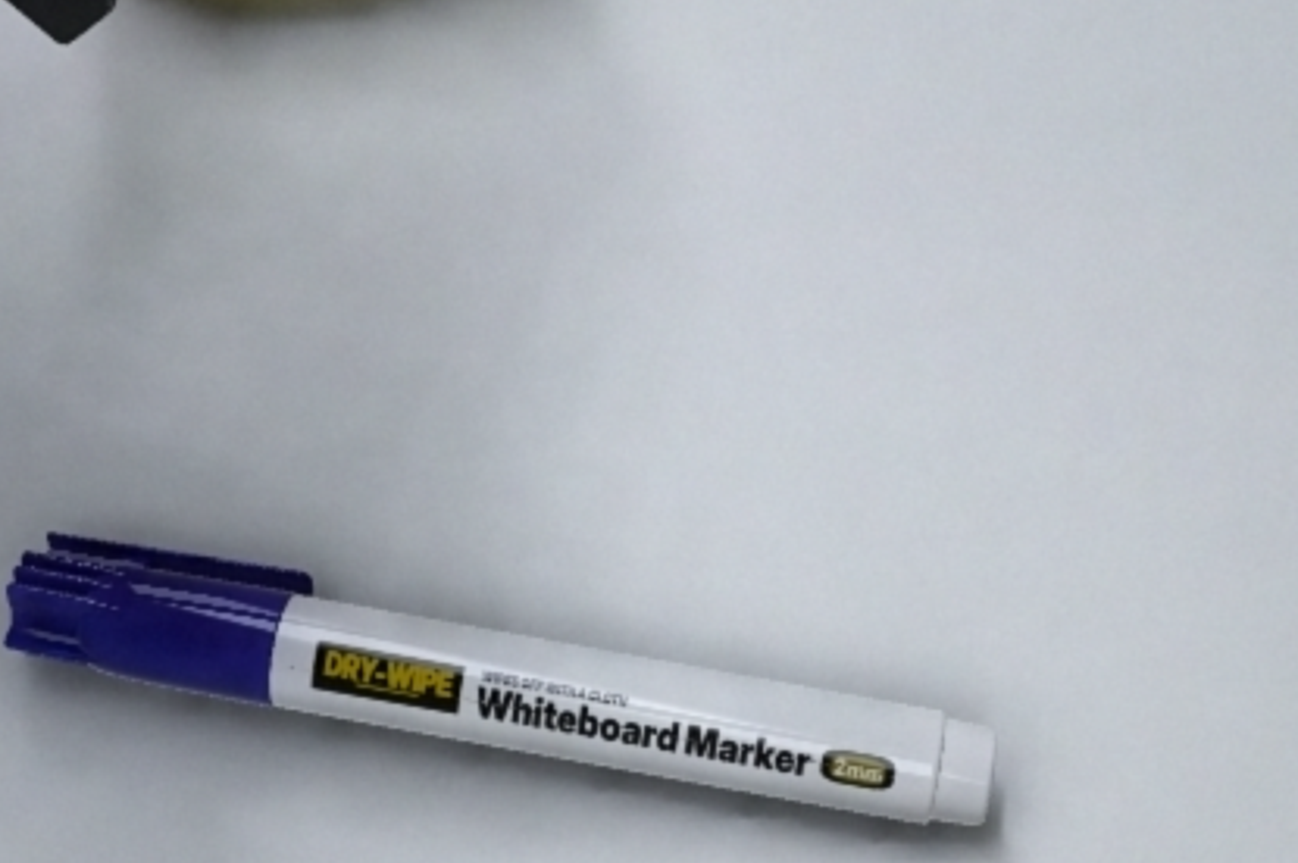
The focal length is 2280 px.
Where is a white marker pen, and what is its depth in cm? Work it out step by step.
Position in the image: (508, 676)
Edges: (272, 647), (991, 778)
Size in pixels = sqrt((991 - 272)^2 + (778 - 647)^2) = 731 px
Real size ≈ 9.3 cm
Distance from the camera = focal length * real size / size in pixels = 2280 * 9.3 / 731 = 29.0 cm
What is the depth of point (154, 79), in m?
0.401
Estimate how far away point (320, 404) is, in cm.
34.8
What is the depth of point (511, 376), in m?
0.352
